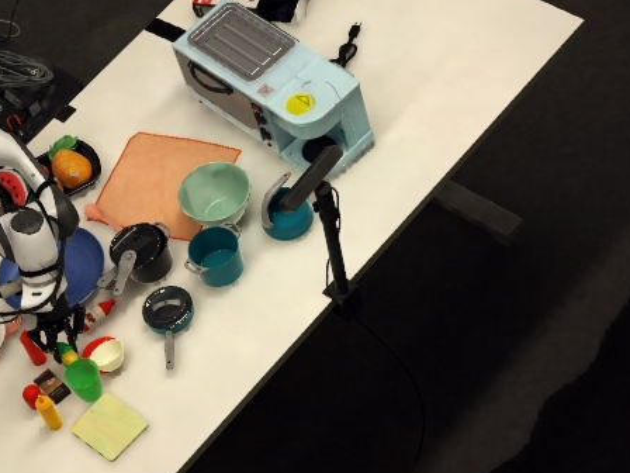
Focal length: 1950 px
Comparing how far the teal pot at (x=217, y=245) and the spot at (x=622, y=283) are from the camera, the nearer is the teal pot at (x=217, y=245).
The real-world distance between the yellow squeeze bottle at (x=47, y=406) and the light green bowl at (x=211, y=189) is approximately 0.66 metres.
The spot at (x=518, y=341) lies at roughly 4.98 metres from the camera.
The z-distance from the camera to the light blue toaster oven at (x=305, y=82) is 4.31 metres.
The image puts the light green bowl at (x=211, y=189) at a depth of 4.41 metres.
